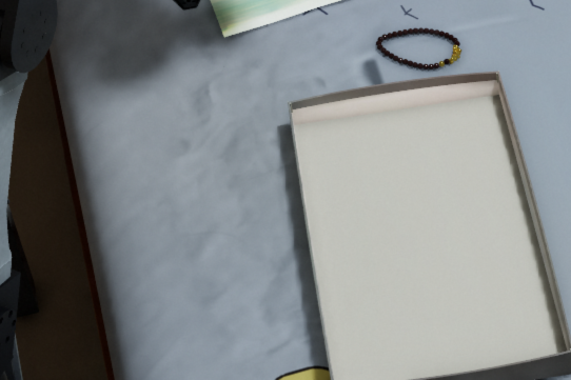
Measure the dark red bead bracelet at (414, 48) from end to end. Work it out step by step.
Real span ≈ 7.5 cm
Edges: (377, 48), (459, 48)
Span in pixels = 459 − 377 = 82 px
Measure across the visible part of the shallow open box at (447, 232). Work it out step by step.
Real span ≈ 19.8 cm
Edges: (309, 255), (541, 218)
Span in pixels = √((541 − 309)² + (255 − 218)²) = 235 px
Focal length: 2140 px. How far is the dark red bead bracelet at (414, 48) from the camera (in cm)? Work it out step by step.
Depth = focal length × real span / span in pixels = 2140 × 7.5 / 82 = 195.7 cm
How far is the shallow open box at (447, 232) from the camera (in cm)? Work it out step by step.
Depth = focal length × real span / span in pixels = 2140 × 19.8 / 235 = 180.3 cm
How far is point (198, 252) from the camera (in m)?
1.856
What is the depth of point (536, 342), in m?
1.732
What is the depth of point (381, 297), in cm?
177.9
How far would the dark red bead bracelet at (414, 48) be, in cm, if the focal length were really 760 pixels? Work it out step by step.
Depth = focal length × real span / span in pixels = 760 × 7.5 / 82 = 69.5 cm
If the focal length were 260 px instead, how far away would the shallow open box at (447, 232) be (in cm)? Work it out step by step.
Depth = focal length × real span / span in pixels = 260 × 19.8 / 235 = 21.9 cm
